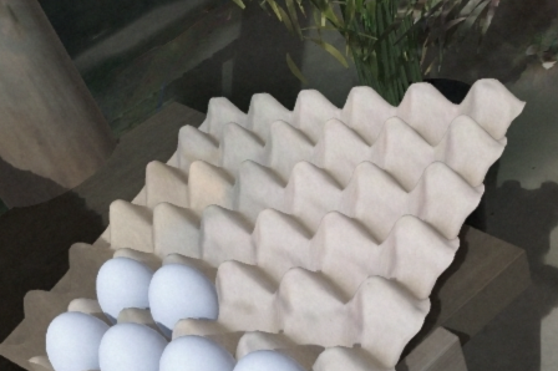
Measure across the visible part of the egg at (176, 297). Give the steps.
Actual span ≈ 3.9 cm
Edge pixels: (150, 309), (212, 283)
Span in pixels = sqrt((212 - 150)^2 + (309 - 283)^2) = 67 px
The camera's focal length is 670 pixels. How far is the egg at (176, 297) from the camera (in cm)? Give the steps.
Distance = focal length * actual span / span in pixels = 670 * 3.9 / 67 = 39.0 cm
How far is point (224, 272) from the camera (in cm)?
39.0
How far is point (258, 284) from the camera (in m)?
0.39
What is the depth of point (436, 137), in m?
0.47
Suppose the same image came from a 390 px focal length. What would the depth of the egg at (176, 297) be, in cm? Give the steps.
Distance = focal length * actual span / span in pixels = 390 * 3.9 / 67 = 22.7 cm
